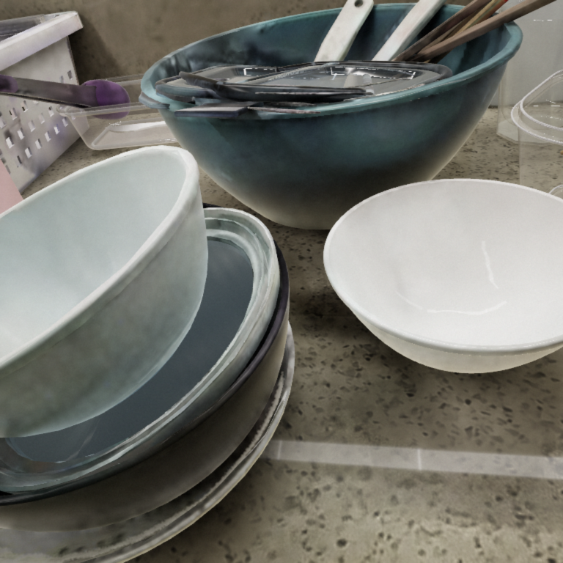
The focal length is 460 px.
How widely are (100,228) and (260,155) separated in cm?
9.7

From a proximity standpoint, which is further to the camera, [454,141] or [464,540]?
[454,141]

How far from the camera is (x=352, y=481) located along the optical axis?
0.645 feet

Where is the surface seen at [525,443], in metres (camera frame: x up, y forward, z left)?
(-0.069, 0.199, -0.105)

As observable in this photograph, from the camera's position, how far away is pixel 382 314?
244 millimetres

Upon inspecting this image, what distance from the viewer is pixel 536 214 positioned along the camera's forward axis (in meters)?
0.239

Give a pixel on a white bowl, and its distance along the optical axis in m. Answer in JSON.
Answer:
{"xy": [476, 273], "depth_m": 0.260}

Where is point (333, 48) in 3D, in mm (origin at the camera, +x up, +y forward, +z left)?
(205, 407, -46)

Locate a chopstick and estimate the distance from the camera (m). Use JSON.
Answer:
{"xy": [481, 30], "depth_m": 0.316}

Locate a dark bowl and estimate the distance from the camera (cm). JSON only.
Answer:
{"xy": [86, 509], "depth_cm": 14.2}

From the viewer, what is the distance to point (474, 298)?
0.256 m

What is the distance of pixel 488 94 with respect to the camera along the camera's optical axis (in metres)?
0.273

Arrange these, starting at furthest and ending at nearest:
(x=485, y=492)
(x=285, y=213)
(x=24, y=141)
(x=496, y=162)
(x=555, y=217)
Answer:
(x=24, y=141) > (x=496, y=162) > (x=285, y=213) > (x=555, y=217) > (x=485, y=492)

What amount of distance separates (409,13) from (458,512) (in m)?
0.374

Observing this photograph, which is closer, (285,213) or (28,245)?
(28,245)

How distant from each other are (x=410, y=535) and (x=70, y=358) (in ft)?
0.460

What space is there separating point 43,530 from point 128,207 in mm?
149

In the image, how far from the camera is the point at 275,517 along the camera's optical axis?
190mm

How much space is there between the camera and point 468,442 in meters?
0.203

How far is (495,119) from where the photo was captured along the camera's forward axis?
1.497 ft
